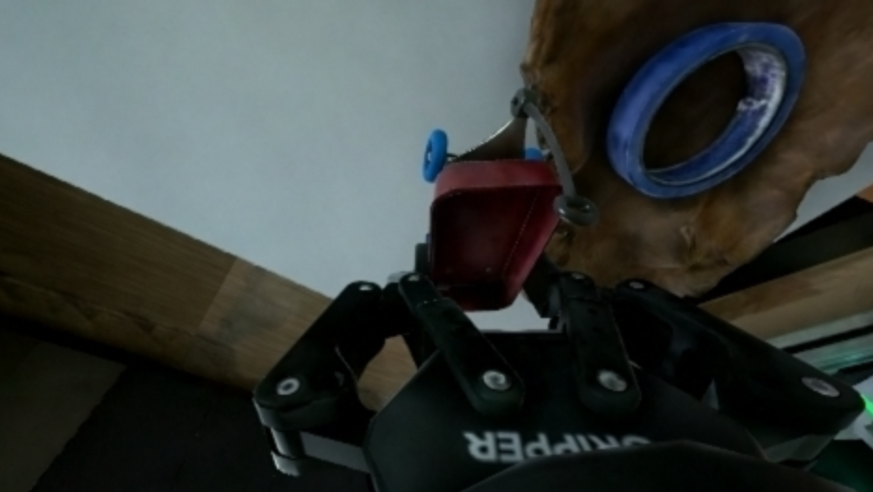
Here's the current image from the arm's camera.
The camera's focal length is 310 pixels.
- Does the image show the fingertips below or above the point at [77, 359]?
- above
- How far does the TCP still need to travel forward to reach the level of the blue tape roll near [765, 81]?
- 69 mm
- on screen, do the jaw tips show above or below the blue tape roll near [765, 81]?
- below
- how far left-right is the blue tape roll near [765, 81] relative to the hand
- 178 mm to the right
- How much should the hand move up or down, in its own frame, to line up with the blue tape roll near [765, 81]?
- 86 mm up
